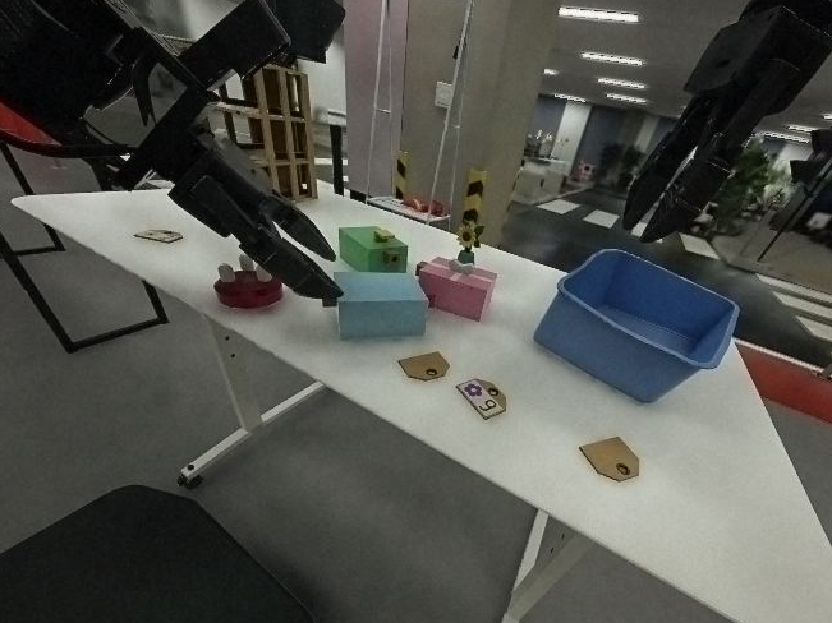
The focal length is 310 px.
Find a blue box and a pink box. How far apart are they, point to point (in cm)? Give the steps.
Blue box: pixel (394, 303), depth ≈ 37.1 cm
Pink box: pixel (477, 300), depth ≈ 45.4 cm
Difference in the image plane ≈ 10.4 cm
Depth difference = 45.4 - 37.1 = 8.3 cm
Total distance = √(difference in the image plane² + depth difference²) = √(10.4² + 8.3²) = 13.3 cm
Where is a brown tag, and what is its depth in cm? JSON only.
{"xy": [602, 453], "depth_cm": 30.5}
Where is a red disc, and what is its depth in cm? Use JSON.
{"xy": [233, 295], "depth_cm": 37.5}
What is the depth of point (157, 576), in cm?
52.8
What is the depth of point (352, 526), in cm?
93.9
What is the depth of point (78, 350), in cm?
128.3
